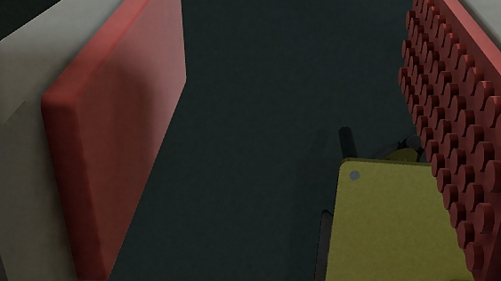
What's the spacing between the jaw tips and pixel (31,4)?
The straight-line distance between the gripper tips and pixel (31,4) is 324 millimeters.
